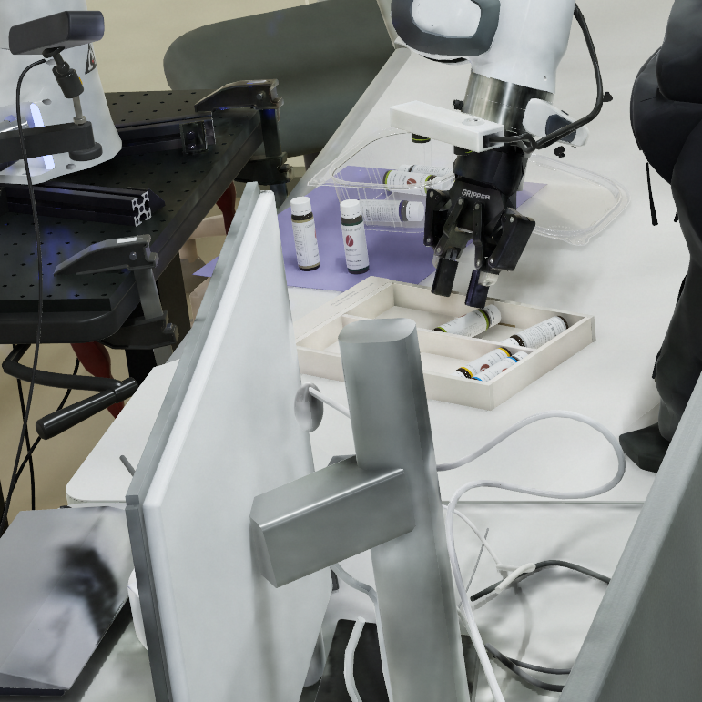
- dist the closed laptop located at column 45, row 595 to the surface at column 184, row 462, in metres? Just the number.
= 0.76
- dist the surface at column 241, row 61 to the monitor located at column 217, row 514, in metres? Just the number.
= 2.99
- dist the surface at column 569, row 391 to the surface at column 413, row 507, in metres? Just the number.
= 0.88
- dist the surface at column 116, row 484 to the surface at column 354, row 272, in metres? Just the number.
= 0.51
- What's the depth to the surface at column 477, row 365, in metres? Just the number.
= 3.74
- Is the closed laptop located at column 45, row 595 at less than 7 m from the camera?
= Yes
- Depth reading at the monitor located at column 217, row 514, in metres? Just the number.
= 2.70
